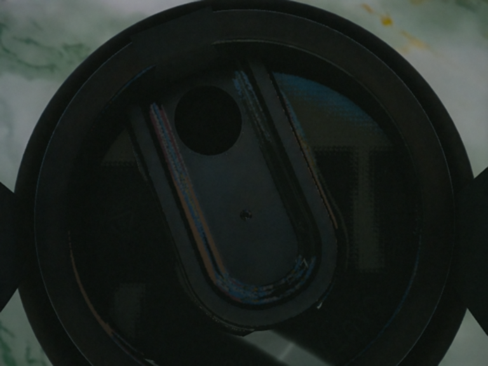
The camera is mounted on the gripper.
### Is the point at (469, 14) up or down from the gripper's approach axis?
It's up.

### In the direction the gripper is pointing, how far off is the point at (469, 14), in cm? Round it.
8 centimeters more.

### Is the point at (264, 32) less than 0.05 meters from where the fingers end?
yes

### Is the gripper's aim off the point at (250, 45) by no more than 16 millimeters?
no

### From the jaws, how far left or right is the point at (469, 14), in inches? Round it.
Estimate: 3 inches to the right.

